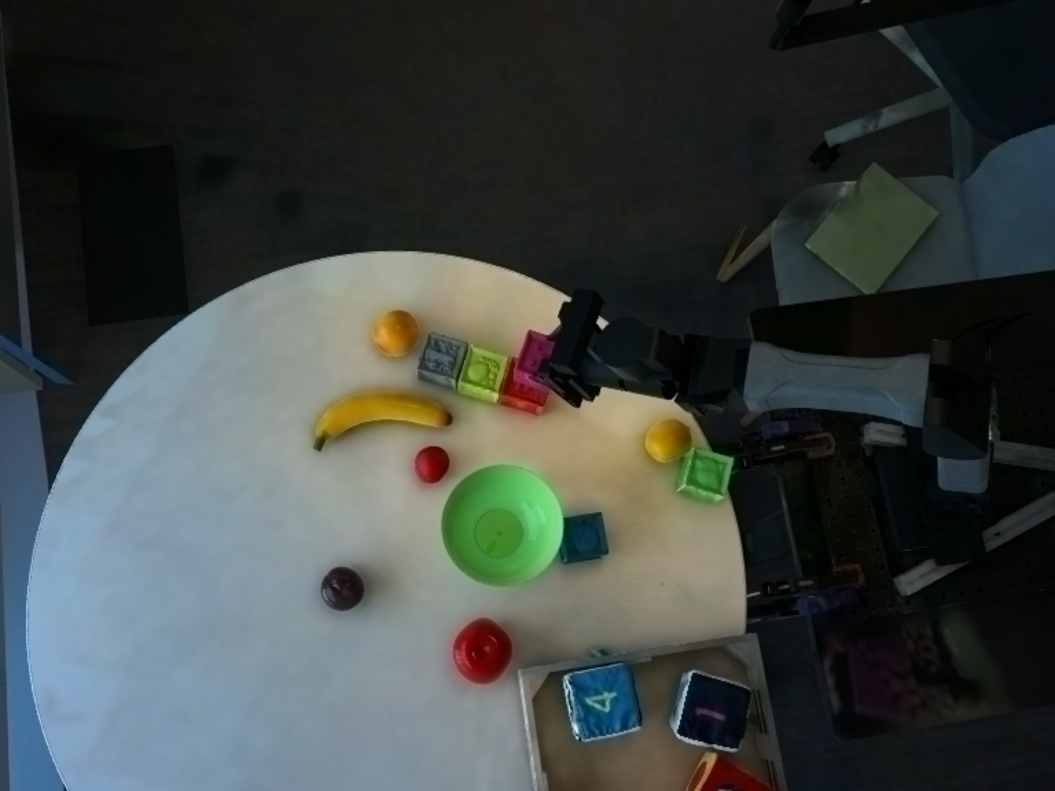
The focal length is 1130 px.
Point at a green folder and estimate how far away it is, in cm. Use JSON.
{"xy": [861, 249], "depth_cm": 228.1}
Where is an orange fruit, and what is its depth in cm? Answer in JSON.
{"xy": [396, 335], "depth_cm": 147.3}
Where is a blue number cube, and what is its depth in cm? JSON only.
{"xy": [603, 716], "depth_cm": 134.7}
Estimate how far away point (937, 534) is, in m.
1.503
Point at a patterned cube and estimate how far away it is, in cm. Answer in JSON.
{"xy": [701, 703], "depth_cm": 135.9}
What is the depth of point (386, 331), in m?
1.473
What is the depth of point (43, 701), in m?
1.389
